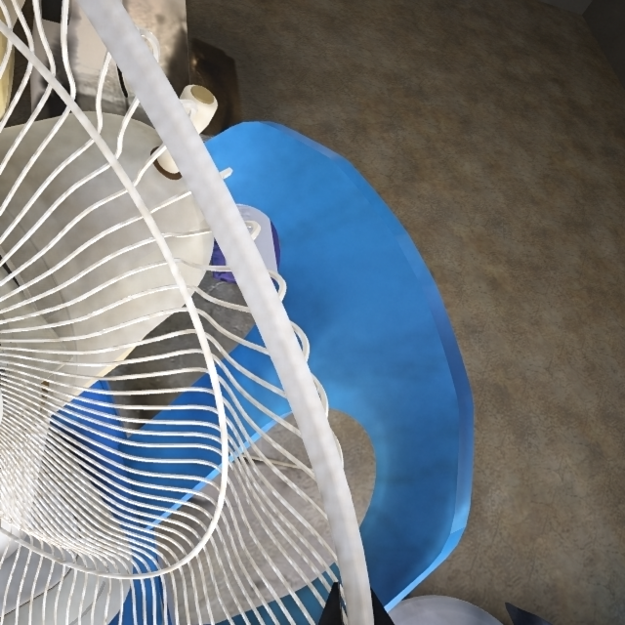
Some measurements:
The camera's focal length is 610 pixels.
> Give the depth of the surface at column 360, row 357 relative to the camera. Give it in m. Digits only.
0.413
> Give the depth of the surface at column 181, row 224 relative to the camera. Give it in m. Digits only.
0.275
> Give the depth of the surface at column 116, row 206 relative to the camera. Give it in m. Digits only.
0.245
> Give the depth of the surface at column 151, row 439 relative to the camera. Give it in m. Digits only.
0.594
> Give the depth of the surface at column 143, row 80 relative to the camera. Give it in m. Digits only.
0.077
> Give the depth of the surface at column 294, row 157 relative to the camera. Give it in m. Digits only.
0.450
